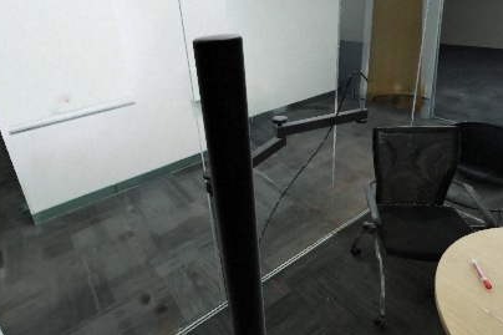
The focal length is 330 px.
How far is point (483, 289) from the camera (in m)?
1.101
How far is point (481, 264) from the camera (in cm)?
119.5
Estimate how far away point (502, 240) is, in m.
1.290
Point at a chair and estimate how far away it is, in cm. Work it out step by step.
Pixel: (408, 204)
Edges: (358, 234), (479, 195)
Span in pixels = √((479 - 358)² + (234 - 195)²) = 127 px
Physical span ≈ 70.2 cm
Distance from the camera = focal length × physical span / span in pixels = 330 × 70.2 / 127 = 182.4 cm
